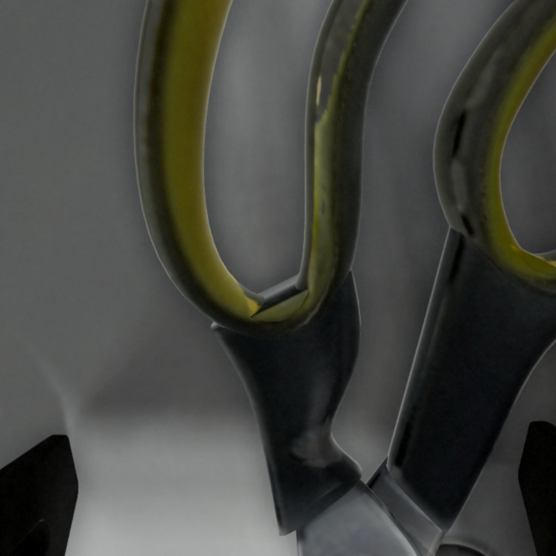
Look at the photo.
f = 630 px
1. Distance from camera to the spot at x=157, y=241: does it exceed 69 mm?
yes
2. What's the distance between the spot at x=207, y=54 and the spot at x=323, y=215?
29 mm
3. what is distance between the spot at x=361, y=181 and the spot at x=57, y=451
69 mm
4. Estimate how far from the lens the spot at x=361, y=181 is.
97 mm
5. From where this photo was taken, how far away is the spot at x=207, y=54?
92 mm
